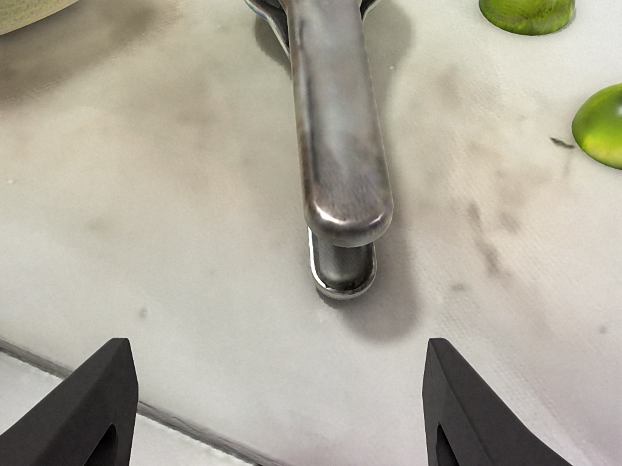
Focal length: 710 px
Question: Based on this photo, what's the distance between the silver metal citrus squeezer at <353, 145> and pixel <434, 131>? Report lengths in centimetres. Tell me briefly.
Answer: Around 8.4 cm, point to point.

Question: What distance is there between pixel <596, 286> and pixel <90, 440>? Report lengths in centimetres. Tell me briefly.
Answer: roughly 19.6 cm

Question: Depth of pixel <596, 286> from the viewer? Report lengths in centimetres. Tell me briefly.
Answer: About 24.8 cm from the camera.

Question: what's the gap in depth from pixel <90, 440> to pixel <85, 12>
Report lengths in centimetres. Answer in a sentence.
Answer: I'd say 23.6 cm.

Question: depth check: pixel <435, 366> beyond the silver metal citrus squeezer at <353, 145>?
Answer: No

